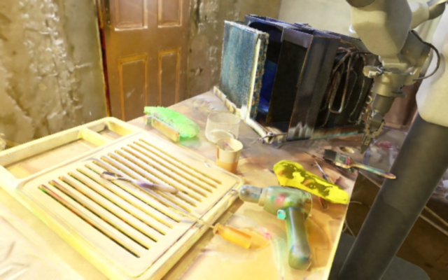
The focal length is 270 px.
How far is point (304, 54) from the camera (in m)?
1.007
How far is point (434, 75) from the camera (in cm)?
68.6
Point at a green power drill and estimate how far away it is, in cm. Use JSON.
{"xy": [285, 205], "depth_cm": 60.3}
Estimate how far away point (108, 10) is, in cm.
160.3
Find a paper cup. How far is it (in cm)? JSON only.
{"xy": [227, 151], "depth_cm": 71.9}
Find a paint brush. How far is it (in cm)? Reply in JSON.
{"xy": [346, 159], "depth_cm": 87.3}
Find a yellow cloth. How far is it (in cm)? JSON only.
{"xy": [291, 169], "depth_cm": 71.0}
